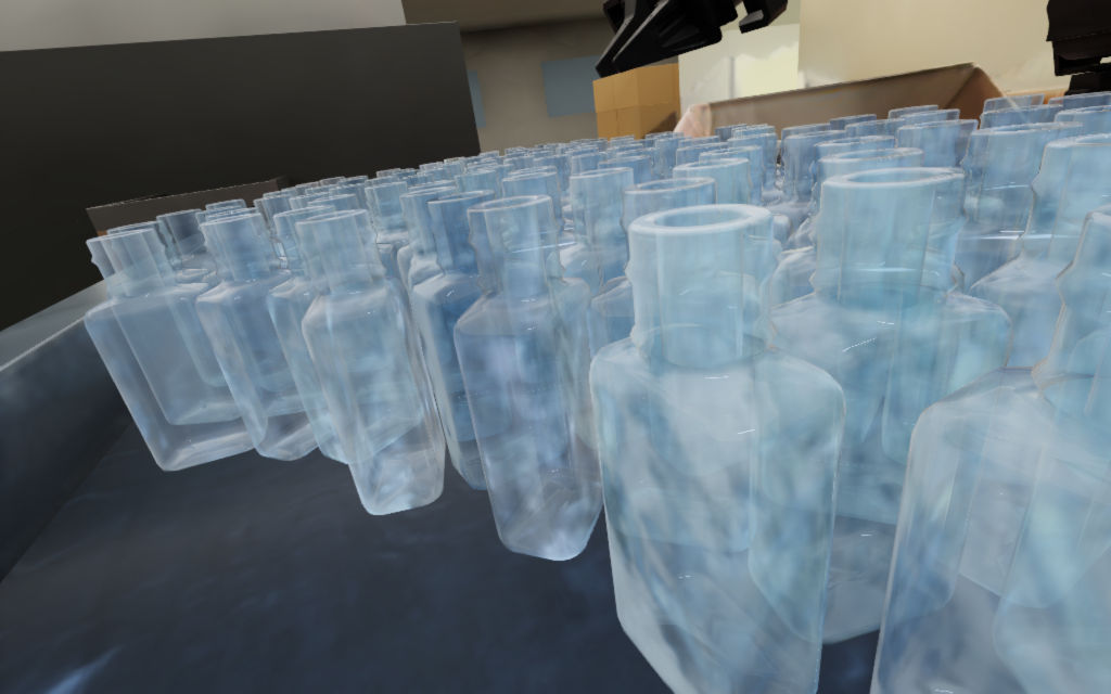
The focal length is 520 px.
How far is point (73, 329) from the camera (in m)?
0.209
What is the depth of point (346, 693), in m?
0.100
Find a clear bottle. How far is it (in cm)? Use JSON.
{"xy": [545, 308], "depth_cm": 10.3}
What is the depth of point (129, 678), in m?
0.109
